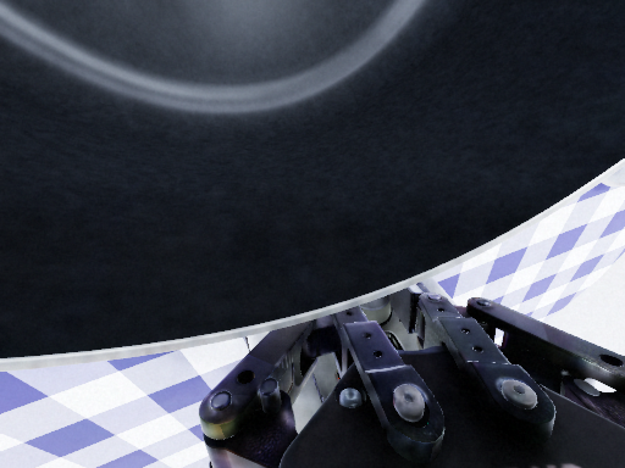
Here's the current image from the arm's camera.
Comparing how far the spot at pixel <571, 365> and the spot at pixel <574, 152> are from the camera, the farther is the spot at pixel <571, 365>.
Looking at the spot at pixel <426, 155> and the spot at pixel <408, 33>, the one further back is the spot at pixel <408, 33>.
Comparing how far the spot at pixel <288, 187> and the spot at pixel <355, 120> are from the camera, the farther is the spot at pixel <355, 120>.
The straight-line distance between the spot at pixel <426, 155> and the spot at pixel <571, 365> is 3.2 inches.
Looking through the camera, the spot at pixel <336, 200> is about 3.1 inches away.
